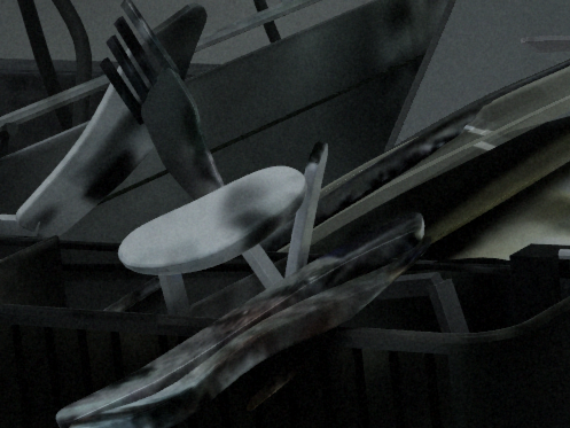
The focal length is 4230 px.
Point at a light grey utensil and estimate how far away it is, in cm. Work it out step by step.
Pixel: (234, 233)
Edges: (152, 275), (280, 166)
Size in pixels = sqrt((280 - 152)^2 + (275 - 166)^2) = 168 px
Actual size: about 4.1 cm
Distance = focal length * actual size / size in pixels = 4230 * 4.1 / 168 = 103.2 cm
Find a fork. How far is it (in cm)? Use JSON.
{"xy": [177, 119], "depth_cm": 108.4}
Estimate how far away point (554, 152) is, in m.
1.16
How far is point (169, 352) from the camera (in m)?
1.03
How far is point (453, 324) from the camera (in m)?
1.04
